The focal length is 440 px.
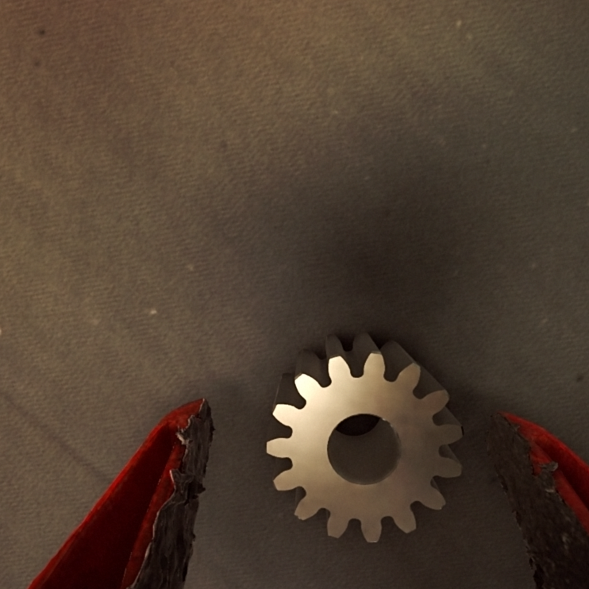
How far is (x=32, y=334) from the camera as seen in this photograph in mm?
121

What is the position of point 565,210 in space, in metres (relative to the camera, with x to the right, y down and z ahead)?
(0.069, -0.021, 0.113)

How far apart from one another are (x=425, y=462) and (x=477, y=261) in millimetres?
52

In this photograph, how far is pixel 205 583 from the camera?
0.126 m

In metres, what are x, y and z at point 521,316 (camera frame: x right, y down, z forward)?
(0.059, 0.006, 0.115)

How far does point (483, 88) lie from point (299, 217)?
0.183 ft

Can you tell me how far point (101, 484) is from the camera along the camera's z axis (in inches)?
4.90

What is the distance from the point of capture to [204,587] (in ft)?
0.413

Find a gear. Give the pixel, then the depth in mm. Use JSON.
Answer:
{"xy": [408, 419], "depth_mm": 93}

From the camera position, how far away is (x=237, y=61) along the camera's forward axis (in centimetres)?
11.3

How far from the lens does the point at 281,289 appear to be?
0.117 m

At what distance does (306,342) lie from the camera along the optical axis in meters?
0.118

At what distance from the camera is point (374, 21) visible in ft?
0.362

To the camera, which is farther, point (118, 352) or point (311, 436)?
point (118, 352)

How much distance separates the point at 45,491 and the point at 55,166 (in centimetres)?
9.0

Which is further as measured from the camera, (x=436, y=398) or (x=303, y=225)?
(x=303, y=225)

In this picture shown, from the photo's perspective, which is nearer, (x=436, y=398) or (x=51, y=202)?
(x=436, y=398)

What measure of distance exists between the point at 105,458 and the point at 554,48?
0.520 ft
